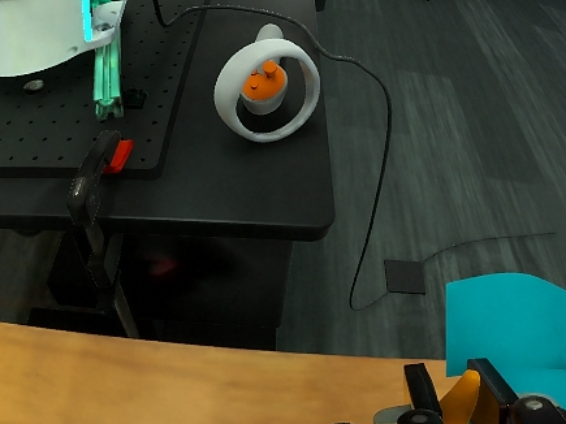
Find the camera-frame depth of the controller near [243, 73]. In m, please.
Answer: 0.394m
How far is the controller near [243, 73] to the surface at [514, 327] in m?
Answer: 0.296m
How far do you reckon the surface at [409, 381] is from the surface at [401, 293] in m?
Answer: 1.128m
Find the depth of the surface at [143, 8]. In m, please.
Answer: 0.600m
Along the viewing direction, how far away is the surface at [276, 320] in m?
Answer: 0.566m
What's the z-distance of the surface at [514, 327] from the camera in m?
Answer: 0.177m
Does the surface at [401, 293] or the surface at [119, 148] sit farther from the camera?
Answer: the surface at [401, 293]
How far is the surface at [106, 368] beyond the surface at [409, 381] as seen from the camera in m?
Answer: 0.152m
